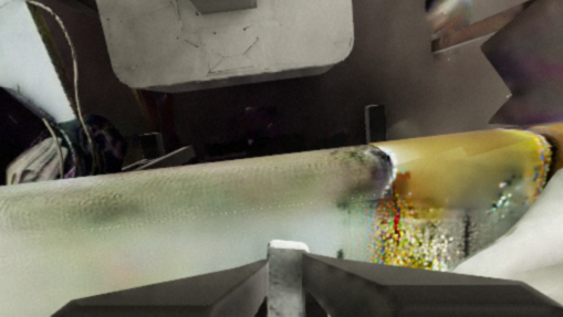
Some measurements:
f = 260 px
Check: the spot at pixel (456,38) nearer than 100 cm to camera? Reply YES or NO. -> YES
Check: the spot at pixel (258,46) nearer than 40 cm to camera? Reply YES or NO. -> NO
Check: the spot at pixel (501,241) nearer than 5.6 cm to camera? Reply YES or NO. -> NO
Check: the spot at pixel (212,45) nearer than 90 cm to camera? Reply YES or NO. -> YES
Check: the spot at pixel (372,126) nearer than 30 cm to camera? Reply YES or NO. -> NO
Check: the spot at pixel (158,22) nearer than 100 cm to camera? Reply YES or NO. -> YES
